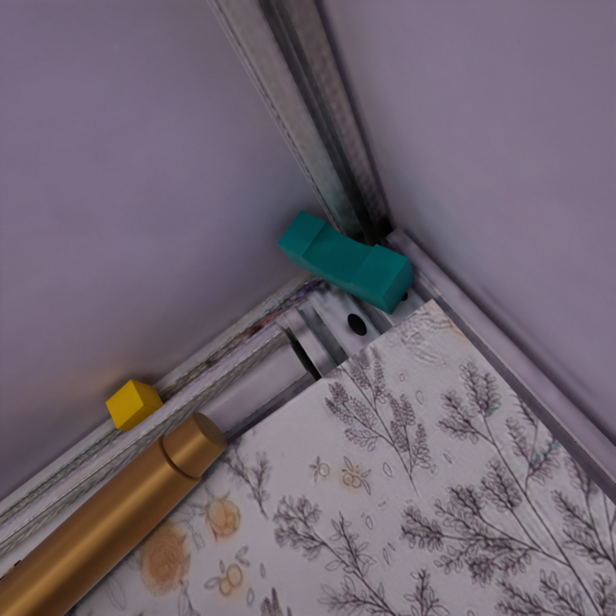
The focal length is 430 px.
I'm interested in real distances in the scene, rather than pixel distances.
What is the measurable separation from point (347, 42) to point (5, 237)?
165 millimetres

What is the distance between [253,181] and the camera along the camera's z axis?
237 millimetres

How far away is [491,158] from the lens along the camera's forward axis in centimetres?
12.8

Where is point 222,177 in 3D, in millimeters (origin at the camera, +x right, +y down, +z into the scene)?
(-44, -68, 225)

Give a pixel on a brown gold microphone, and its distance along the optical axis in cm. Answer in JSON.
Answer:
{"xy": [100, 533], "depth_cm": 20.1}

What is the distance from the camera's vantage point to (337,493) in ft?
0.66

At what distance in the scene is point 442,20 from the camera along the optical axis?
0.11 m

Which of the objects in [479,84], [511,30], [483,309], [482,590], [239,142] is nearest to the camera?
[511,30]

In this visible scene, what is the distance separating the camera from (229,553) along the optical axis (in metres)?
0.21

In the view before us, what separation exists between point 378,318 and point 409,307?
0.069ft

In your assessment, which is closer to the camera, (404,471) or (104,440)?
(404,471)

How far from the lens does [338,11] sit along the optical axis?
0.501ft

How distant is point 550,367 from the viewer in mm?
205

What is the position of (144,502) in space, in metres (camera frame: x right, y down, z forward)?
(-0.077, 0.091, 0.203)

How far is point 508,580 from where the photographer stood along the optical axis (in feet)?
0.55

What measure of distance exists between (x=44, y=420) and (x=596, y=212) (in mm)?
329

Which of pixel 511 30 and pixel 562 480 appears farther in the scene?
pixel 562 480

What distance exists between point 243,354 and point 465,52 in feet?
0.66
